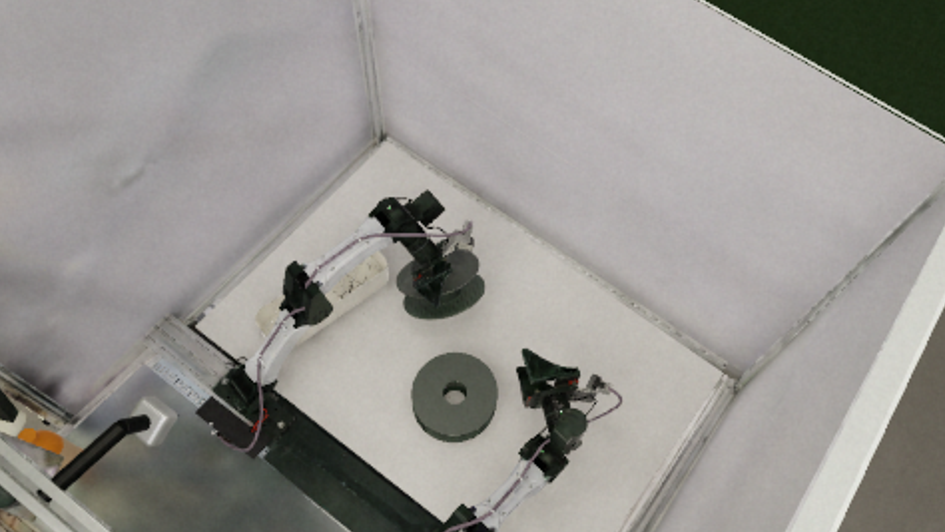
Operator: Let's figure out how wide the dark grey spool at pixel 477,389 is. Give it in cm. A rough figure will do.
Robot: 20 cm wide.
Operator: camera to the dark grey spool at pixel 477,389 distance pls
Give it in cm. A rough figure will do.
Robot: Estimated at 182 cm.
